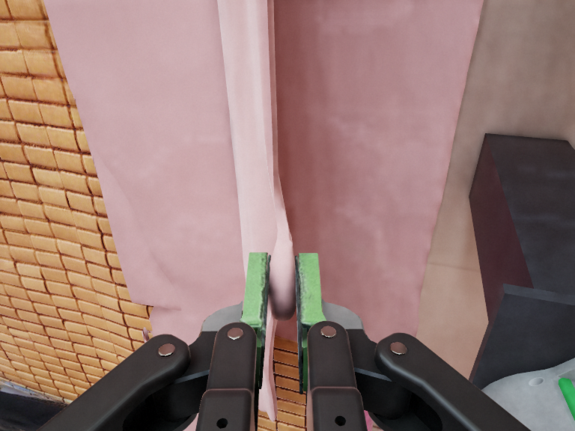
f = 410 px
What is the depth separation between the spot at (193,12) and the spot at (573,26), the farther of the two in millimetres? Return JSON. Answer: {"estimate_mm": 391}
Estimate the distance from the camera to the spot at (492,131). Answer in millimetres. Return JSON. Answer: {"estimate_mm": 755}
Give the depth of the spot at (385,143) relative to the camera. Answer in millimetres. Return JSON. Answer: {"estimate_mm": 278}
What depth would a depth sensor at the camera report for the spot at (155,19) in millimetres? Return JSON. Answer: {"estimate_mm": 264}
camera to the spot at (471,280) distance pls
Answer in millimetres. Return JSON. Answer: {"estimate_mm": 929}
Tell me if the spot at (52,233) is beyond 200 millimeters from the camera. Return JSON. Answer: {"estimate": true}
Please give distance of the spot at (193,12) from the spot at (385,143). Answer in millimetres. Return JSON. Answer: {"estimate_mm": 148}
